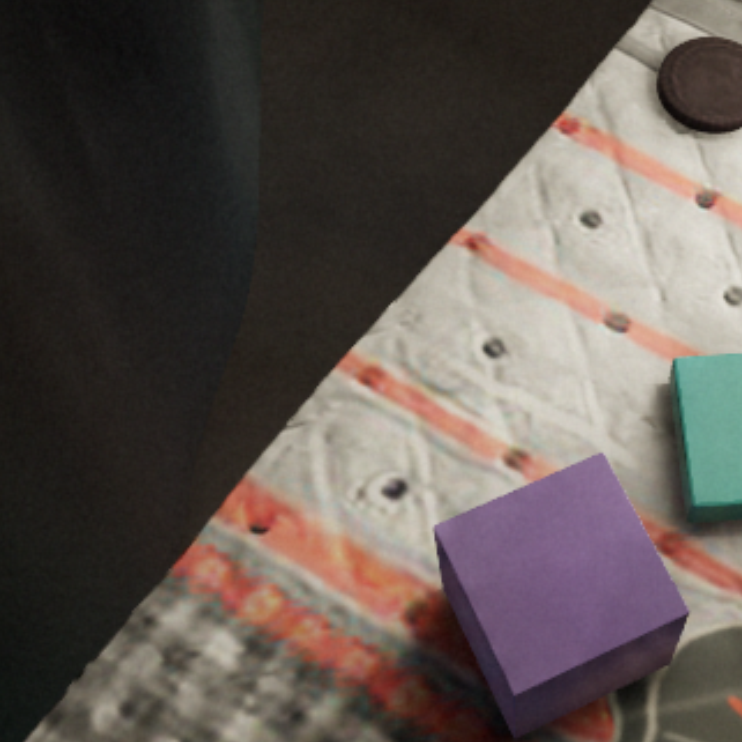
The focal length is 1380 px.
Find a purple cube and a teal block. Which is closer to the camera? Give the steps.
Purple cube: pixel (588, 565), depth ≈ 42.4 cm
Teal block: pixel (731, 410), depth ≈ 49.5 cm
Comparison: 42.4 < 49.5
Closer: purple cube
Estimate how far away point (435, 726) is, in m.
0.462
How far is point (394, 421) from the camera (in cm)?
50.8
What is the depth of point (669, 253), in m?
0.543
